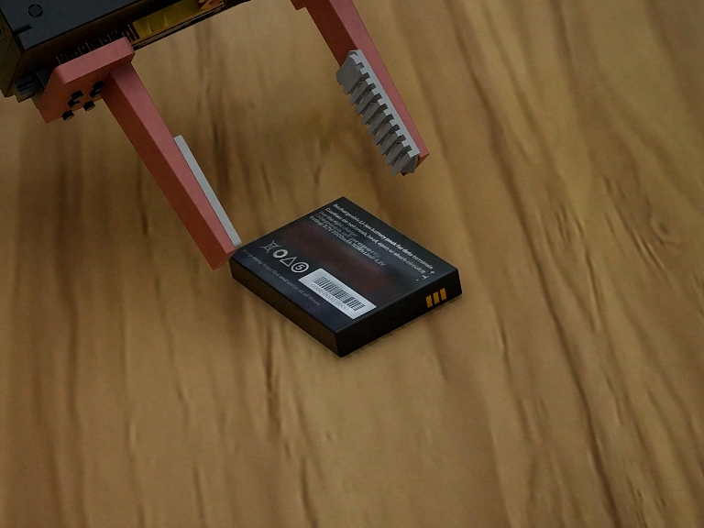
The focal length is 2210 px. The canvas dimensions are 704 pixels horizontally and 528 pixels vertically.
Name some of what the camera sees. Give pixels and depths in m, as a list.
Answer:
- black battery [381, 284]: 0.715 m

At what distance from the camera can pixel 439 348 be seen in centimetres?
69.8

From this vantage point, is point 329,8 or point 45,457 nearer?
point 45,457

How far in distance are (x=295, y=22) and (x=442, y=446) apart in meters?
0.304

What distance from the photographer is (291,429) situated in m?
0.676

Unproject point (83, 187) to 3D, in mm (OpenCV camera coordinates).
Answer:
(-101, -29, 827)

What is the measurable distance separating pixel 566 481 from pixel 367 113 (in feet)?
0.547

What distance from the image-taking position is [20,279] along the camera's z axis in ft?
2.557

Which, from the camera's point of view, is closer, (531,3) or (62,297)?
(62,297)

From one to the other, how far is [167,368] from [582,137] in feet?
0.592

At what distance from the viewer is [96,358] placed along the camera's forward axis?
728 mm

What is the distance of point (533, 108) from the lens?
0.817m

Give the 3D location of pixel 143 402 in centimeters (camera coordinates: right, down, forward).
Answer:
(-6.6, 4.4, 70.2)

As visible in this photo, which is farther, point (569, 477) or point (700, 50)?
point (700, 50)

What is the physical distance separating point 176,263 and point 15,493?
0.414 feet

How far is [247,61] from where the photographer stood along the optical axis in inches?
35.06

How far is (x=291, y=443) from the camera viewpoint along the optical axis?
0.670 metres

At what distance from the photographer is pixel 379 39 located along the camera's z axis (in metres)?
0.886
